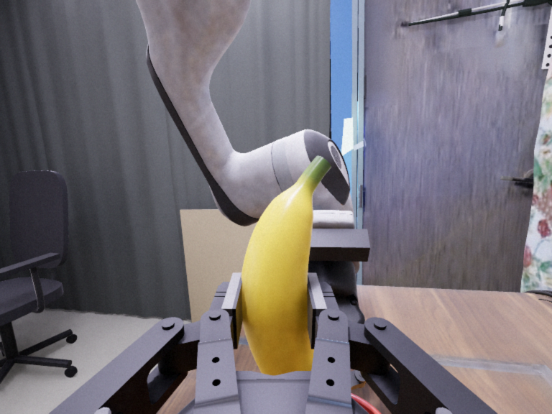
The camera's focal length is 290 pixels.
(1) distance from camera to point <534, 171> (millimeters)? Digits only.
Solution: 703
(2) How far is the yellow banana located at <274, 296> located from point <534, 171> (millimeters)? Digits only.
Solution: 849
(3) What distance separates the yellow banana located at <274, 296> from the camera (millimeters)? Digits only.
Solution: 142
(4) How far does point <483, 234> lie from the point of view of this shot (millimeters)? Digits only.
Solution: 1644
(5) Is the distance from the camera to point <230, 82> greater than the distance to point <380, 361>? Return a boolean.
Solution: true
(6) Where along the depth axis is point <368, 282>, counting from the camera (millimeters)? Digits only.
Solution: 1825
(7) Determine whether point <195, 344> is positioned farther from the camera than point <220, 98>. Return a boolean.
Solution: false
